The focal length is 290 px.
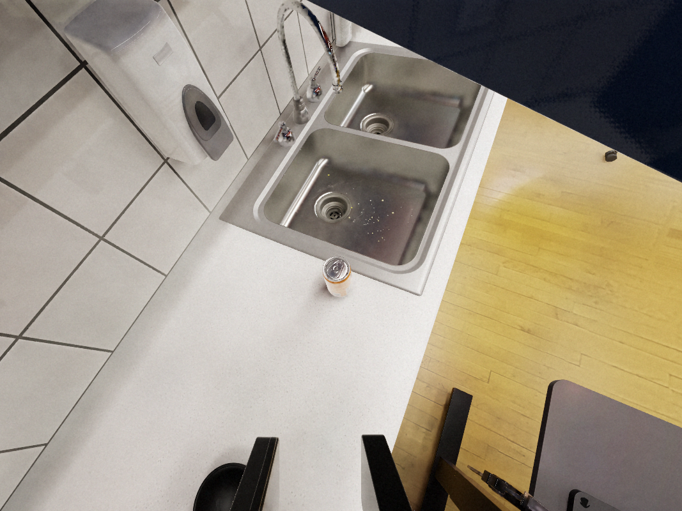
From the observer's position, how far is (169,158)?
591mm

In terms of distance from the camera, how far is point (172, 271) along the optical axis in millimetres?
699

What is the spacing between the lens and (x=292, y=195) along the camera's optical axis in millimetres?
893

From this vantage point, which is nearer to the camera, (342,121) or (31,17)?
(31,17)

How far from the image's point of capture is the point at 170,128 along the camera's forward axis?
481mm

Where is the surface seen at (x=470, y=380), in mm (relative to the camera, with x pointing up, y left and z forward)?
(-561, -573, 1339)

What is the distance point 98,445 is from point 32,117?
0.607 metres

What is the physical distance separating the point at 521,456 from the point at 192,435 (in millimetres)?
1297

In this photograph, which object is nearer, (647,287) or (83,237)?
(83,237)

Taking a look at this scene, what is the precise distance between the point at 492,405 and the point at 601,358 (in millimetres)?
528

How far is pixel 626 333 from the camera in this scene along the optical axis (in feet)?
4.555

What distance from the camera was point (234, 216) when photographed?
29.61 inches

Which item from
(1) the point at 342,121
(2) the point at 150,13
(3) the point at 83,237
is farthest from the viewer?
(1) the point at 342,121

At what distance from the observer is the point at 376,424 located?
0.535 metres

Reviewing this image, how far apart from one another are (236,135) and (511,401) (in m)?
1.495

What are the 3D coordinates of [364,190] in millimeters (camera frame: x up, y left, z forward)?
(211, -69, 922)

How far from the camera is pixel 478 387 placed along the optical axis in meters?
1.326
